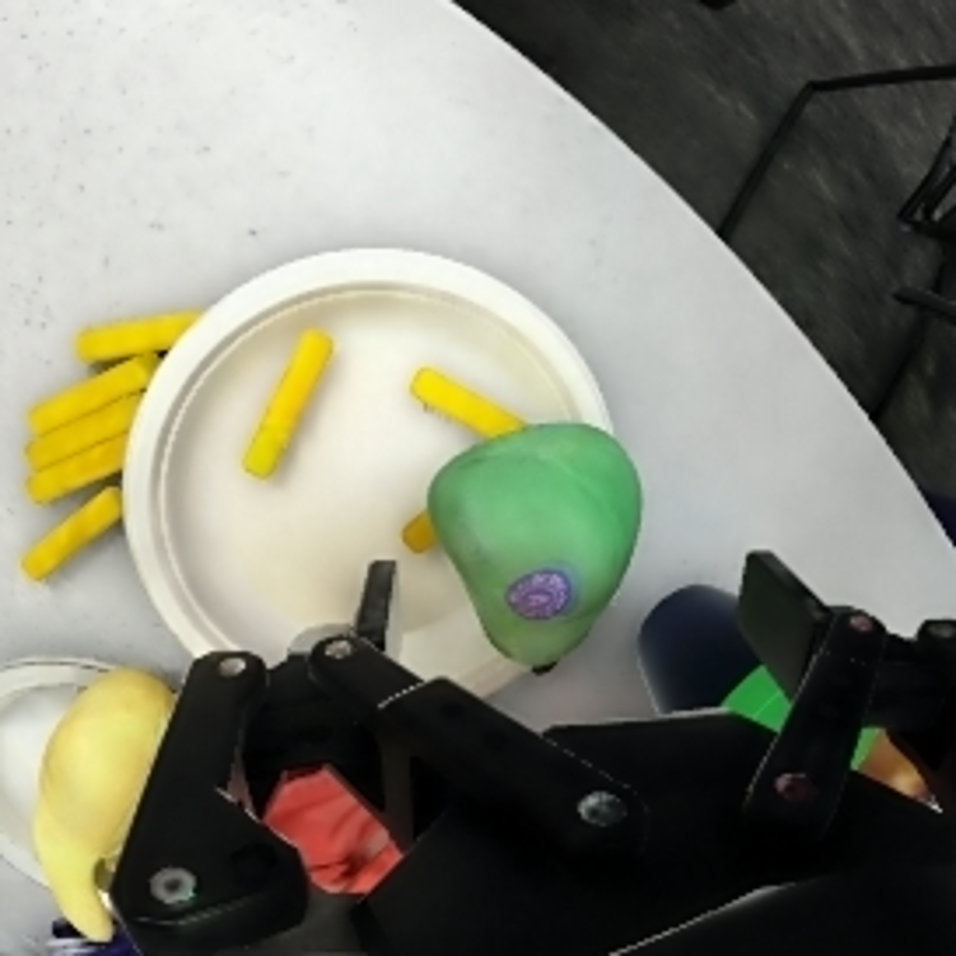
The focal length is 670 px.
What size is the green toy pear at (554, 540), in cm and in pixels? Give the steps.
Real size ~ 6.7 cm
Edge pixels: (501, 434), (595, 621)
Apparent size = sqrt((595 - 501)**2 + (621 - 434)**2) = 209 px
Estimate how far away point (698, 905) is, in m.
0.061
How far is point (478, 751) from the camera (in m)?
0.081
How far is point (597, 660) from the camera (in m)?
0.284
